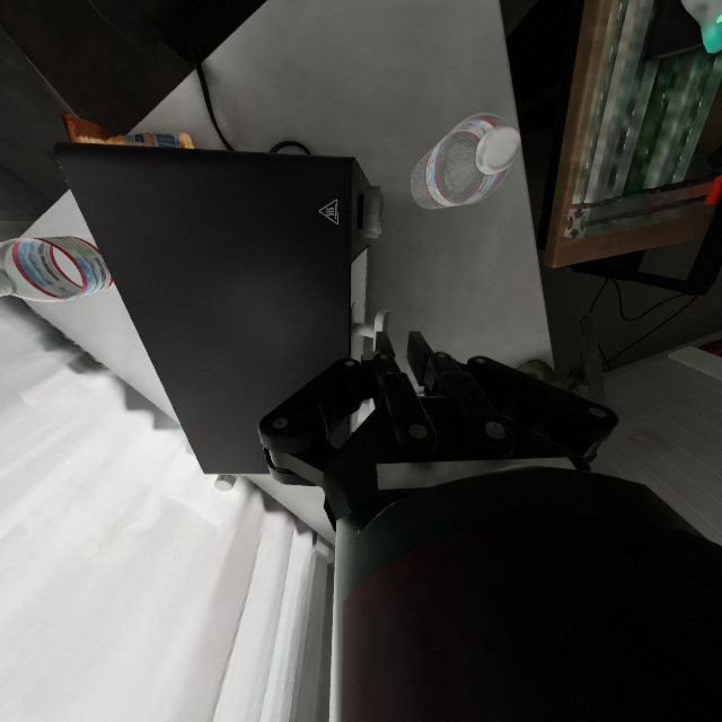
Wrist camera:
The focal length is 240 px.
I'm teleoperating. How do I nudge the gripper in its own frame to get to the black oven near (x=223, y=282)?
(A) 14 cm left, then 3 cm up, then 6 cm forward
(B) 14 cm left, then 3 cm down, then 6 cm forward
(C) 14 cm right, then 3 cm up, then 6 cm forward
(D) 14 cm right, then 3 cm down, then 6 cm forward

A

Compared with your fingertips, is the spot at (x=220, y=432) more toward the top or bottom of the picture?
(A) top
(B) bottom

B

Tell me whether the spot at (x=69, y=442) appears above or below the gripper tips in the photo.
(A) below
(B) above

A

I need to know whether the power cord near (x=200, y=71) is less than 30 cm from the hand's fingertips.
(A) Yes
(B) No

B

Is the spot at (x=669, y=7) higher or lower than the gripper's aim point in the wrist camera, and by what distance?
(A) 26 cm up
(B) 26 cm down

A

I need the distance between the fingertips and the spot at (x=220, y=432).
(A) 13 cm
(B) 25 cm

B

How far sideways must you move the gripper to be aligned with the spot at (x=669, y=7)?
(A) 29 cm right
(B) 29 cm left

A

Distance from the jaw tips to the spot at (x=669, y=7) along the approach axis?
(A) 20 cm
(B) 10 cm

A

